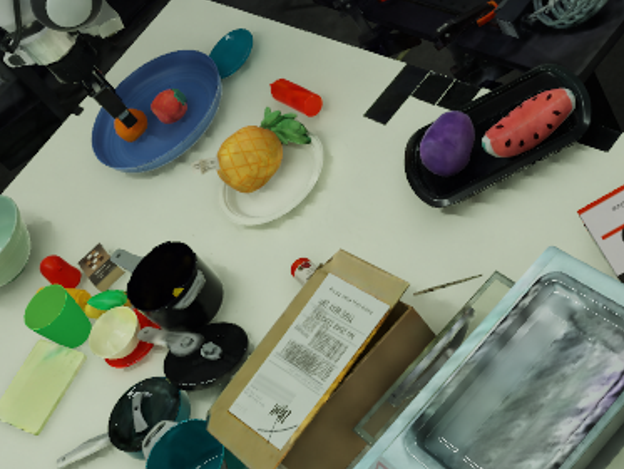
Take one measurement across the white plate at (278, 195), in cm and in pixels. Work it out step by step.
Real size ≈ 17.0 cm
Opposite edges: (224, 214), (322, 154)
Size in pixels = √((322 - 224)² + (214 - 154)²) = 115 px
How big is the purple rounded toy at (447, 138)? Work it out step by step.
Real size ≈ 8.7 cm
Opposite edges: (438, 175), (455, 110)
Size in pixels = √((455 - 438)² + (175 - 110)²) = 67 px
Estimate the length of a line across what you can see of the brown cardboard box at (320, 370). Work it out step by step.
Real size ≈ 15.5 cm
Opposite edges: (269, 331), (370, 408)
Size in pixels = √((370 - 269)² + (408 - 331)²) = 127 px
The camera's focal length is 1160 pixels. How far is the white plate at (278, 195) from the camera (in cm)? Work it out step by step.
Depth = focal length · real size / size in pixels = 1160 · 17.0 / 115 = 171.5 cm
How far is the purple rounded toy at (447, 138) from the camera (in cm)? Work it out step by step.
Depth = focal length · real size / size in pixels = 1160 · 8.7 / 67 = 150.6 cm
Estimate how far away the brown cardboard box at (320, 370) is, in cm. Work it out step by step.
Depth = focal length · real size / size in pixels = 1160 · 15.5 / 127 = 141.6 cm
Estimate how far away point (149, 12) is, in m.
3.65
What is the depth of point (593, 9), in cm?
163.7
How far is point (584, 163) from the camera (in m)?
1.46
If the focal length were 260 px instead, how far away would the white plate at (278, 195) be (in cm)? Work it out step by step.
Depth = focal length · real size / size in pixels = 260 · 17.0 / 115 = 38.4 cm
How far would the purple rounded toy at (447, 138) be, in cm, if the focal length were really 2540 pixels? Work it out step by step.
Depth = focal length · real size / size in pixels = 2540 · 8.7 / 67 = 329.8 cm
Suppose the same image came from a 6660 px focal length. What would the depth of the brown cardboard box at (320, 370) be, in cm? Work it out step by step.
Depth = focal length · real size / size in pixels = 6660 · 15.5 / 127 = 812.8 cm
